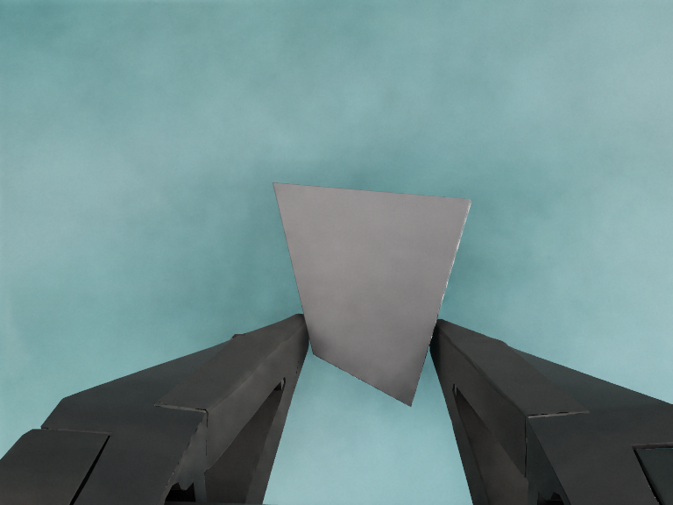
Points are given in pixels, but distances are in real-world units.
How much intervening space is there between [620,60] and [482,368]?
162mm

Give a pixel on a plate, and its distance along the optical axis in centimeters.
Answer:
(372, 314), 16.0 centimeters

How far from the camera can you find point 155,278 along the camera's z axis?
22.1cm

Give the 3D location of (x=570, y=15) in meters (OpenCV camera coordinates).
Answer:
(0.090, -0.092, 0.232)

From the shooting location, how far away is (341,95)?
233 mm

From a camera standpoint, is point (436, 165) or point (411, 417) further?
point (436, 165)

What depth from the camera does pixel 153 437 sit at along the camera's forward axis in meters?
0.09

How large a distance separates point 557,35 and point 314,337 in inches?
6.12

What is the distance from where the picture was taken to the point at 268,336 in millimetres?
144

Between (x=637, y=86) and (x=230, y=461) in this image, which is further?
(x=637, y=86)

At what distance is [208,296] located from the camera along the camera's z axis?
217 mm

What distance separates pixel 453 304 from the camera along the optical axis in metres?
0.21

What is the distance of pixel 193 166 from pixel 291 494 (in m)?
0.12

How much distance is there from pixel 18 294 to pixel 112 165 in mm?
60

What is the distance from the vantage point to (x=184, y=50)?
24.6cm

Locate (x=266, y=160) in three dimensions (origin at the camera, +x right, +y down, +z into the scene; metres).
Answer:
(-0.027, -0.035, 0.229)

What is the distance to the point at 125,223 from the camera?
0.748ft

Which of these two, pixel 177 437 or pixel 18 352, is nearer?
pixel 177 437
